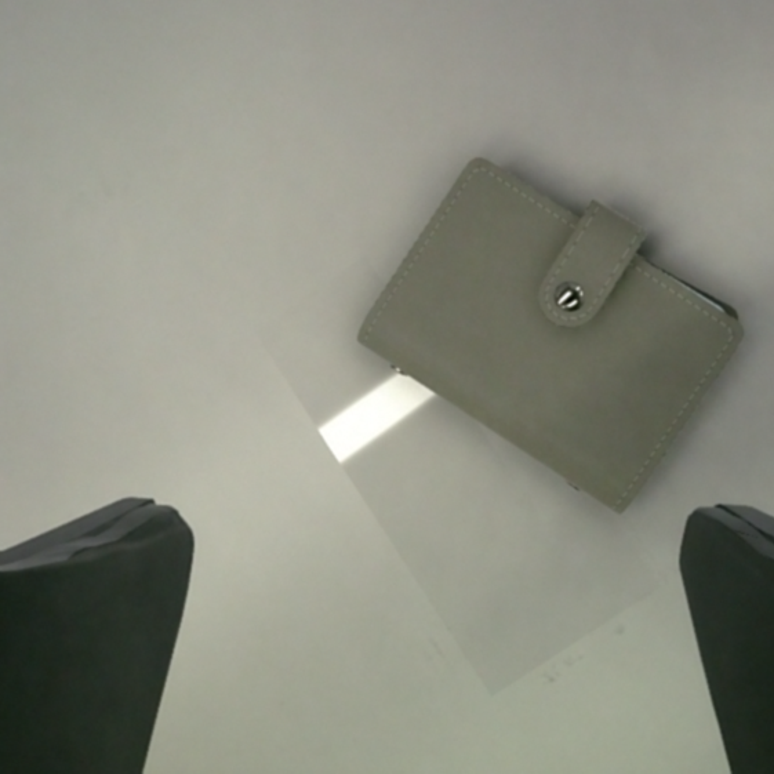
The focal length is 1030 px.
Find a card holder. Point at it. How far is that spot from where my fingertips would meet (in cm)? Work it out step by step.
Where the fingertips would meet: pixel (435, 488), depth ~ 13.7 cm
Card holder: pixel (589, 319), depth ~ 33.1 cm
Ahead = object depth - fingertip depth = 33.1 - 13.7 = 19.4 cm
Right of the fingertips ~ 4.9 cm
Down from the fingertips ~ -2.5 cm
Distance = sqrt(ahead**2 + right**2 + down**2) = sqrt(19.4**2 + 4.9**2 + (-2.5)**2) = 20.2 cm
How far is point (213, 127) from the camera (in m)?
0.379
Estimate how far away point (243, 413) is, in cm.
37.2
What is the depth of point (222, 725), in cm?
36.8
